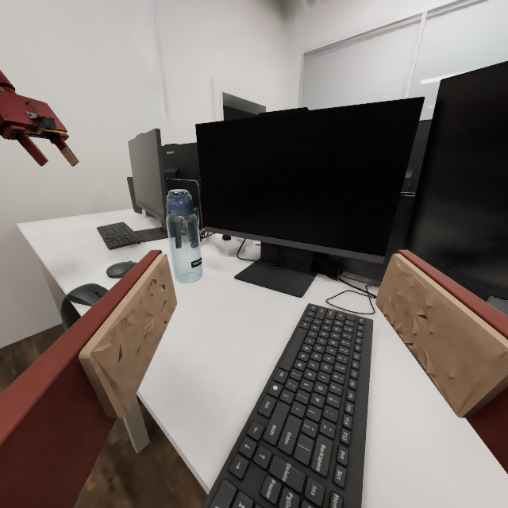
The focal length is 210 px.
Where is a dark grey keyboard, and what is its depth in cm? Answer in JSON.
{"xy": [313, 419], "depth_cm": 27.7}
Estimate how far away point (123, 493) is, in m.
0.77
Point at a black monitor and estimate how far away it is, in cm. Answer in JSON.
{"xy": [303, 160], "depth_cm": 51.6}
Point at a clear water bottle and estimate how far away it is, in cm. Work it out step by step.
Pixel: (186, 271)
Edge pixels: (180, 189), (187, 283)
Apparent size = √((187 − 180)² + (283 − 189)²) = 94 px
Physical size ≈ 26.2 cm
Depth = focal length × physical size / apparent size = 210 × 26.2 / 94 = 58.5 cm
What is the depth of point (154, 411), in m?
0.30
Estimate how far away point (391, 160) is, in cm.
43.3
